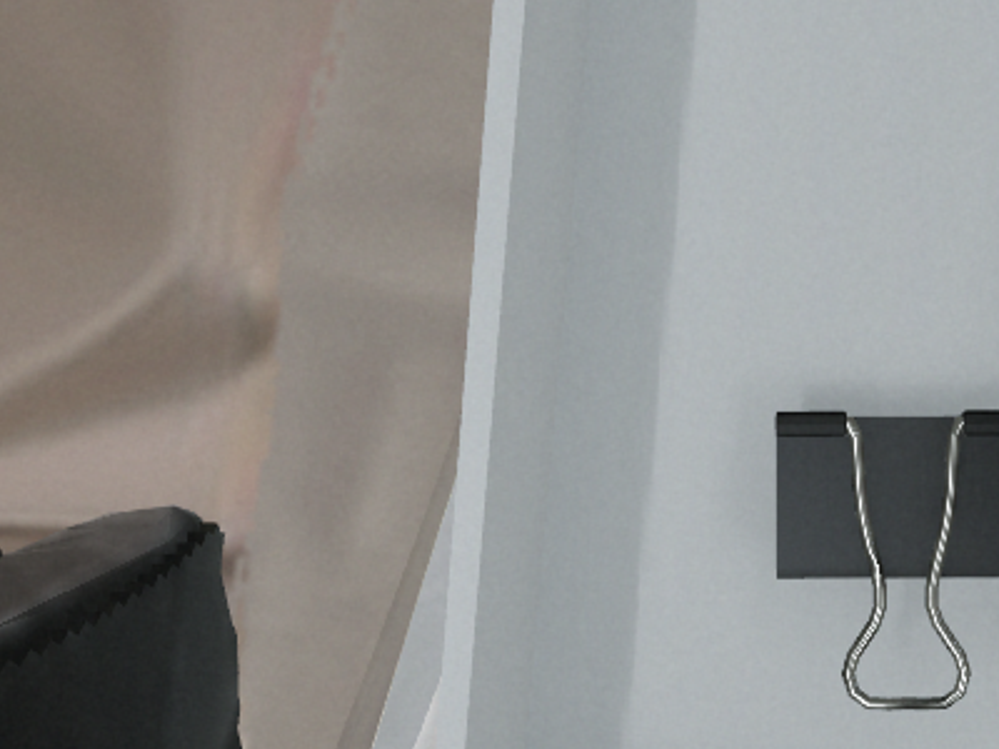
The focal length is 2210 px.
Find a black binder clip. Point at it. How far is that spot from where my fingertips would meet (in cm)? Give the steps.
Where the fingertips would meet: pixel (884, 681), depth ≈ 7.6 cm
Black binder clip: pixel (972, 498), depth ≈ 16.3 cm
Ahead = object depth − fingertip depth = 16.3 − 7.6 = 8.7 cm
Right of the fingertips ≈ 0.9 cm
Down from the fingertips ≈ -0.2 cm
Distance = √(ahead² + right² + down²) = √(8.7² + 0.9² + (-0.2)²) = 8.7 cm
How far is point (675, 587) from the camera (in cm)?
17.1
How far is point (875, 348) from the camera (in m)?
0.167
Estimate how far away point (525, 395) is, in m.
0.155
